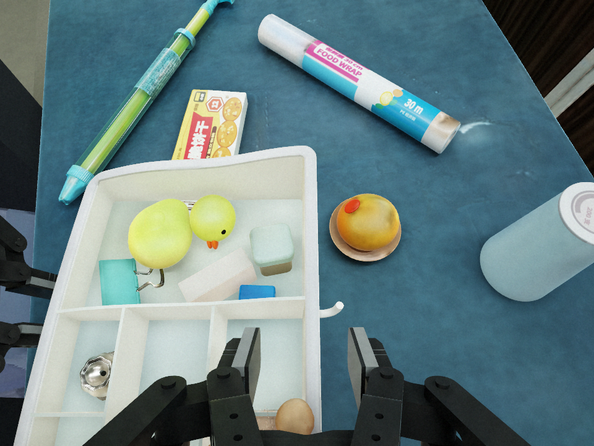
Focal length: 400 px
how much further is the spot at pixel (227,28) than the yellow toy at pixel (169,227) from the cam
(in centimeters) The spot at pixel (227,28) sits deeper in the scene than the yellow toy at pixel (169,227), by 37.5 cm.
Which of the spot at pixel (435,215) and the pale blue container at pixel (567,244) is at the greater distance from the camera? Comparing the pale blue container at pixel (567,244) and the spot at pixel (435,215), the more distant object is the spot at pixel (435,215).
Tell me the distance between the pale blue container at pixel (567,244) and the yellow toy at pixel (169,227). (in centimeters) The distance of the pale blue container at pixel (567,244) from the yellow toy at pixel (169,227) is about 32.3 cm.
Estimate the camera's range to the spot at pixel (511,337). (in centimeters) From the look of it, the spot at pixel (511,337) is 42.3 cm from the camera.
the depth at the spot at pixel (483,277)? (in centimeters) The spot at pixel (483,277) appears at a camera distance of 45.1 cm.
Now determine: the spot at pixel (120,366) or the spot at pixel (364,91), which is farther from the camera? Out of the spot at pixel (120,366) and the spot at pixel (364,91), the one further from the camera is the spot at pixel (364,91).
